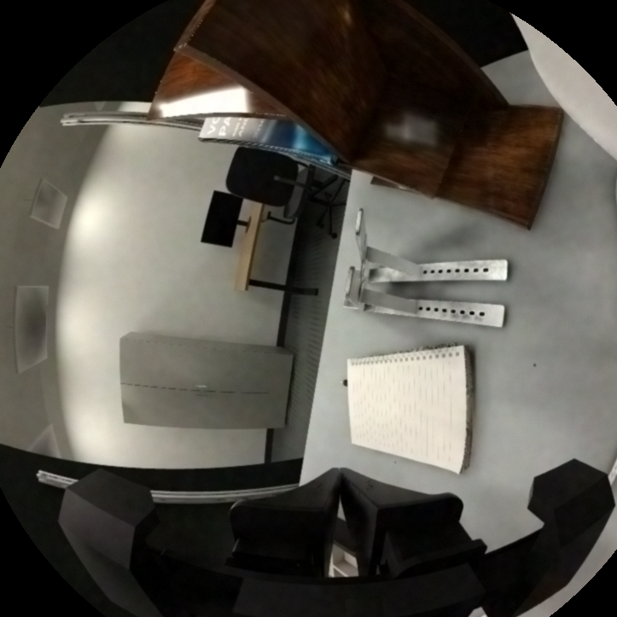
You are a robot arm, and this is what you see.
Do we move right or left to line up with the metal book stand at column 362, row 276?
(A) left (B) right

B

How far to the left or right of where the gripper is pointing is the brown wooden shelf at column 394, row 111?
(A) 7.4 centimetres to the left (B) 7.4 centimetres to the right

B

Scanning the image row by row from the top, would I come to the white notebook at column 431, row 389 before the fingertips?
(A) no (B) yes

B

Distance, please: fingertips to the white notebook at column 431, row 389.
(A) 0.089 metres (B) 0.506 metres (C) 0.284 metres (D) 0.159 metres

D

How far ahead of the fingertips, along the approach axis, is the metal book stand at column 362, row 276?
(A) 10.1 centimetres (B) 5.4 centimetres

A

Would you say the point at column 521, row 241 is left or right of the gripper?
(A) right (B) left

A

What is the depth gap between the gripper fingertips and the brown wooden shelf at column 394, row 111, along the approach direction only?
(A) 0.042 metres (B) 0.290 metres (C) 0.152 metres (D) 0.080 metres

D

